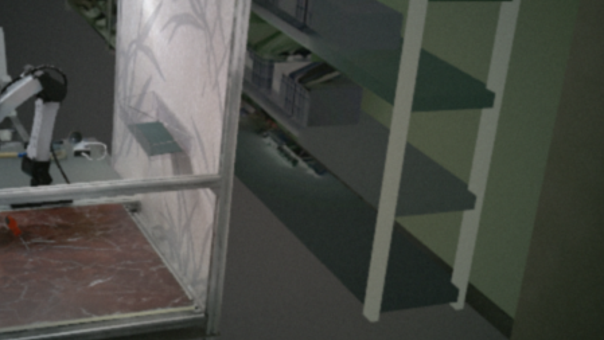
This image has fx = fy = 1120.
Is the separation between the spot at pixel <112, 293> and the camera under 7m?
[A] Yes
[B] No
[A] Yes

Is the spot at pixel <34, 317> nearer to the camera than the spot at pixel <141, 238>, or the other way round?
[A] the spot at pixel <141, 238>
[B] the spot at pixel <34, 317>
[B] the spot at pixel <34, 317>

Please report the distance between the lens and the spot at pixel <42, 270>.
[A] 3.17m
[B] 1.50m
[A] 3.17m

